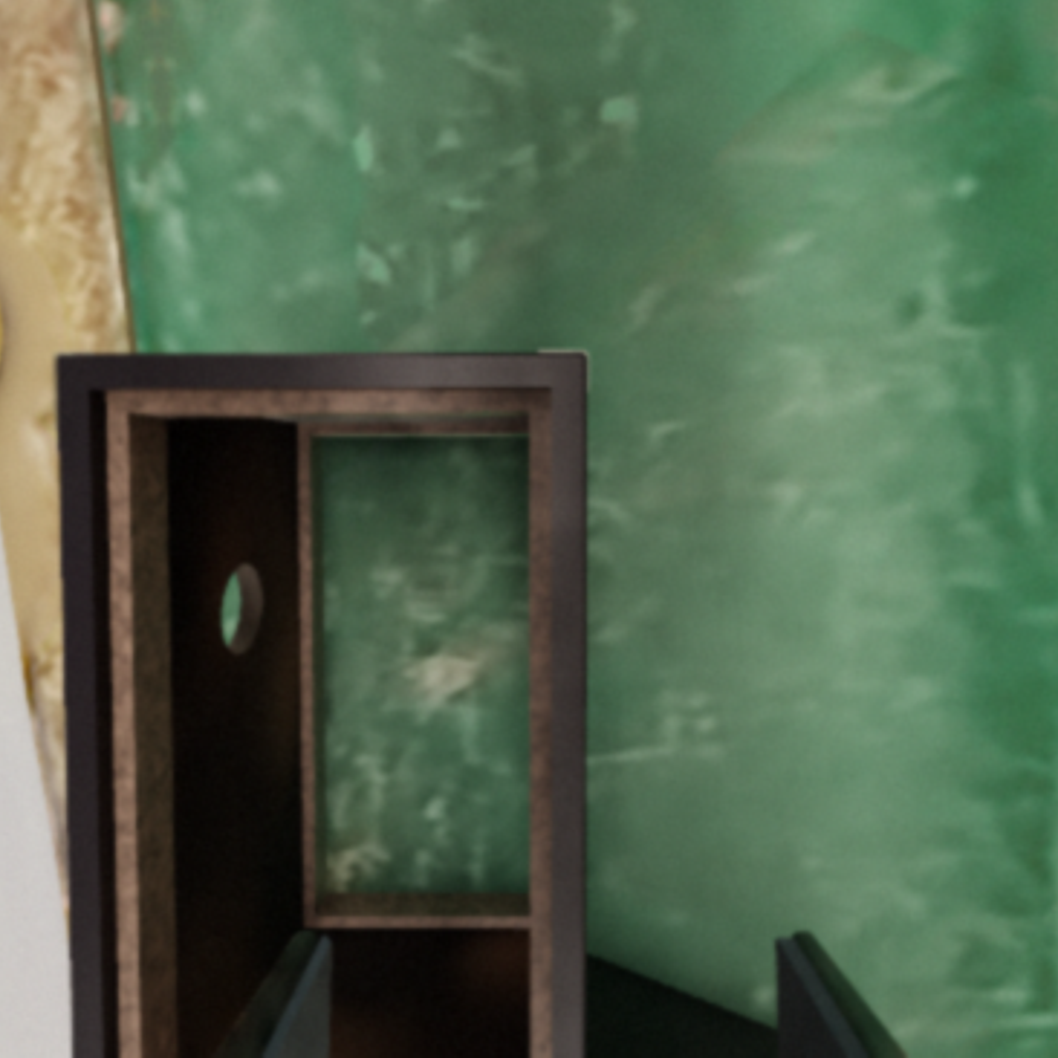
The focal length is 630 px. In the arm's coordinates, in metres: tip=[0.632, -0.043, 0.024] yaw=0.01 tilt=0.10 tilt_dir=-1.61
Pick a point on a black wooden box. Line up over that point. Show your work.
Black wooden box: pixel (157, 715)
Spot straight below the gripper: (551, 900)
Gap right in the picture: about -0.090 m
Gap up in the picture: about 0.036 m
Picture right, in the arm's axes = (cos(yaw), sin(yaw)) = (cos(0.01), sin(0.01)) = (1.000, 0.010)
Picture up, in the arm's axes = (-sin(yaw), cos(yaw)) = (-0.010, 1.000)
Move = gap right * picture right + gap up * picture up = -0.090 * (1.000, 0.010) + 0.036 * (-0.010, 1.000) = (-0.090, 0.035) m
Target = tip + move = (0.632, -0.043) + (-0.090, 0.035) = (0.542, -0.008) m
Length of the move = sqrt((-0.090)^2 + 0.035^2) = 0.097 m
Lined up before the move (within 0.02 m)? 0.097 >= 0.02, so no
